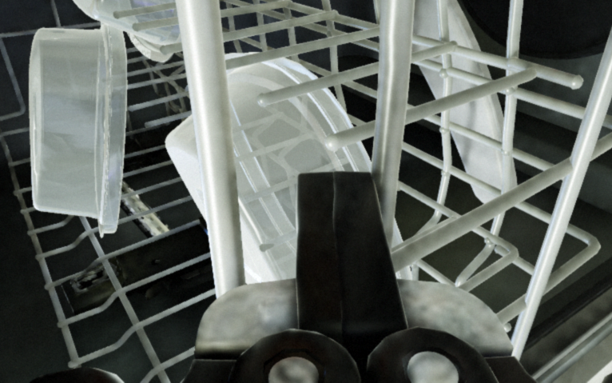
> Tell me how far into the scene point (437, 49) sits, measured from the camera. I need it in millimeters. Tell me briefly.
Relative to the camera, point (437, 49) sits at a depth of 175 millimeters.
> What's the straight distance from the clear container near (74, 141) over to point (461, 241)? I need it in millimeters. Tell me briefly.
The segment joining the clear container near (74, 141) and point (461, 241) has a length of 348 millimeters.
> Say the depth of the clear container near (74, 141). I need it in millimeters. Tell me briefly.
The range from the camera to the clear container near (74, 141) is 333 millimeters.
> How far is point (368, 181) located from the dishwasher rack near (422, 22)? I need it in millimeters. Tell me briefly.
The segment joining point (368, 181) and the dishwasher rack near (422, 22) has a length of 199 millimeters.
